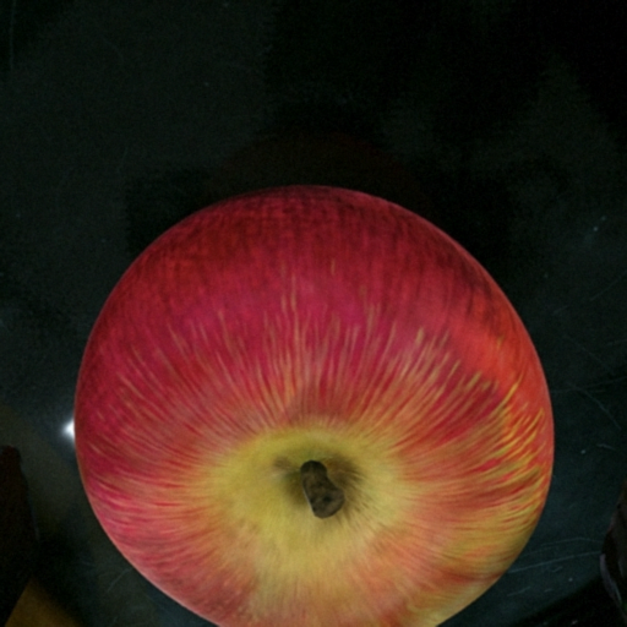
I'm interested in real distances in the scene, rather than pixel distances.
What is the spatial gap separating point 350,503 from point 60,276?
8.6 cm

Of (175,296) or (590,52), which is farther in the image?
(590,52)

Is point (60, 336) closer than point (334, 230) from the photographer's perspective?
No

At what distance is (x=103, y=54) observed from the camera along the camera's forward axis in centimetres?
11.5

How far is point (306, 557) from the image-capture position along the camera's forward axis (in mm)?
84

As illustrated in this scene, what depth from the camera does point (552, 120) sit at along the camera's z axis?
120 mm

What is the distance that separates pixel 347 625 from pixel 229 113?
0.093 metres

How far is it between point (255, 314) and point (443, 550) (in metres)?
0.040

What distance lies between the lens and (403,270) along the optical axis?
0.233ft

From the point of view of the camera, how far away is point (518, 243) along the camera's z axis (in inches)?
5.11

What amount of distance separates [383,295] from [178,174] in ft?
0.236

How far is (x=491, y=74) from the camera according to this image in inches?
4.59

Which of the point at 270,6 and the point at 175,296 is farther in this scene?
the point at 270,6

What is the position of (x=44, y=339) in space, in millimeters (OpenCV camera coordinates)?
(-63, 6, 140)

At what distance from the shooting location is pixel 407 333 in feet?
0.223

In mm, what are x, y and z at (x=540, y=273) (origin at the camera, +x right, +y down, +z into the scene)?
(50, -9, 133)

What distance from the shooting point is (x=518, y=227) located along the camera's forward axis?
0.129m

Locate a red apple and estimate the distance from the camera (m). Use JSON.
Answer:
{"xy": [211, 414], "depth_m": 0.071}
